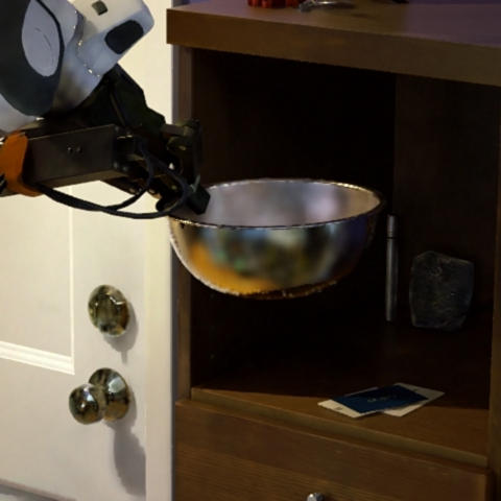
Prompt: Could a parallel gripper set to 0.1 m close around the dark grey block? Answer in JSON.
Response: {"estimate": true}

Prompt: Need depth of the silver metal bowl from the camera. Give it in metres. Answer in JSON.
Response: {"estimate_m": 1.86}

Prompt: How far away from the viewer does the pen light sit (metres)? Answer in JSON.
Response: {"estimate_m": 2.30}

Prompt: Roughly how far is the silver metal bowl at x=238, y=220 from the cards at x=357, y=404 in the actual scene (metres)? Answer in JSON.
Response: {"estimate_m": 0.27}

